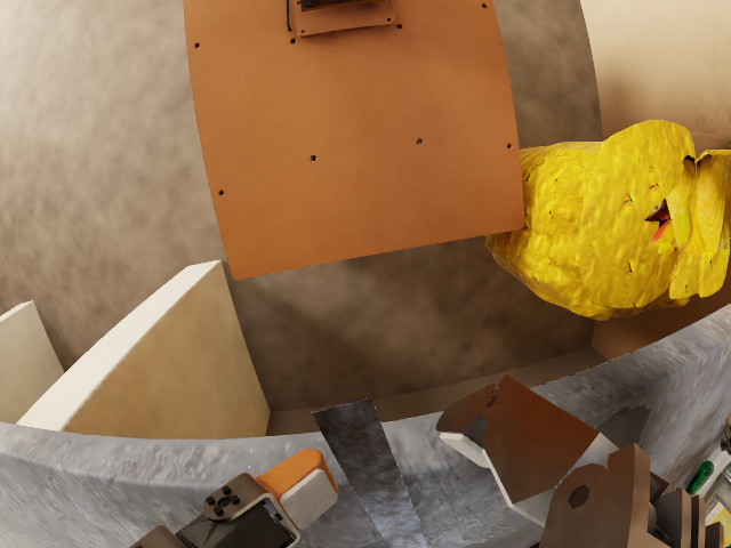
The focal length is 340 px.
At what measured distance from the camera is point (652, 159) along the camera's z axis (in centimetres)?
40.6

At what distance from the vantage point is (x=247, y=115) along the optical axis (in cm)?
52.3

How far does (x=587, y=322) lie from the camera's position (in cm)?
110.1

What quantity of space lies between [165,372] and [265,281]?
456mm

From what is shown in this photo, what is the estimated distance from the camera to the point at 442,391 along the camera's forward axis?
109.8cm

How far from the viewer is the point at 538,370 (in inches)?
42.94

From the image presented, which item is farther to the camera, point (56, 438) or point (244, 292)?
point (244, 292)

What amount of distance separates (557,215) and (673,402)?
44.2 centimetres

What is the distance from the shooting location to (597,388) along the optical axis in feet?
0.60

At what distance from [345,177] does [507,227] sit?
1.069 ft

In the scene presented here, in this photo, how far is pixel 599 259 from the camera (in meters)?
0.46

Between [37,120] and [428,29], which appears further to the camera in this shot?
[37,120]

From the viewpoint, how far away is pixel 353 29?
479 millimetres

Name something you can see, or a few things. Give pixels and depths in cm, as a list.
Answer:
- green handled screwdriver (695, 476): 24.1 cm
- flat metal strip (356, 438): 14.4 cm

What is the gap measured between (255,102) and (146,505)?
577mm

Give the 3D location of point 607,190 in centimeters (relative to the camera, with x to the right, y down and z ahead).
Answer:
(37.7, -13.1, 42.9)

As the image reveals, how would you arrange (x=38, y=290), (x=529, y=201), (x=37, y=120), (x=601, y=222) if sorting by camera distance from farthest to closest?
(x=38, y=290) > (x=37, y=120) > (x=529, y=201) > (x=601, y=222)

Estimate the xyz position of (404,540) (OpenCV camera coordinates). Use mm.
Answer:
(27, 182, 183)
